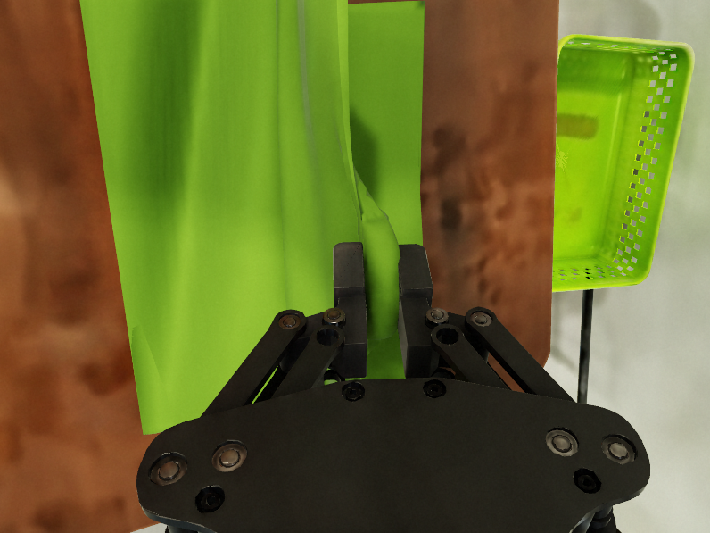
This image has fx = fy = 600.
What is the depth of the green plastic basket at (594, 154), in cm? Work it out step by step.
True size ~ 27.2 cm
Edges: (620, 286), (626, 37)
Size in the image = sqrt((626 - 620)**2 + (286 - 37)**2) = 249 px
Distance from the camera = focal length * true size / size in the image = 600 * 27.2 / 249 = 65.5 cm
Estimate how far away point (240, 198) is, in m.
0.22
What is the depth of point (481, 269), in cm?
29.4
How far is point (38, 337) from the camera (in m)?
0.23
